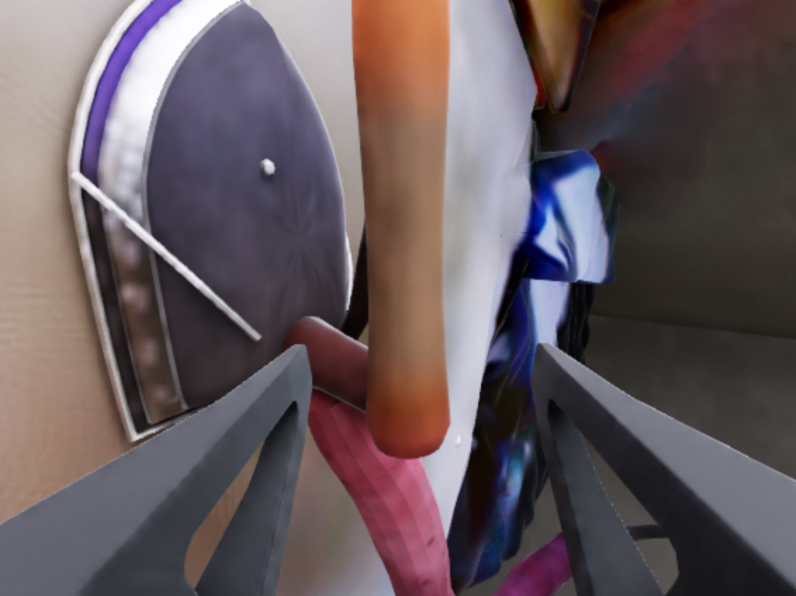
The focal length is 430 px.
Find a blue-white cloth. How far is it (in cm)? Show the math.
Pixel: (573, 197)
Edges: (556, 281), (564, 150)
Size in pixels = sqrt((564 - 556)**2 + (281 - 150)**2) = 131 px
Real size ~ 21.4 cm
Distance = focal length * real size / size in pixels = 430 * 21.4 / 131 = 70.2 cm
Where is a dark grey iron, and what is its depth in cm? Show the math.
Pixel: (155, 149)
Edges: (69, 191), (444, 191)
Size in pixels = 444 - 69 = 375 px
Real size ~ 15.3 cm
Distance = focal length * real size / size in pixels = 430 * 15.3 / 375 = 17.5 cm
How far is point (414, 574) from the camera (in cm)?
28.7
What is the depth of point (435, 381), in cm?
17.6
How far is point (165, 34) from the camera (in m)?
0.187
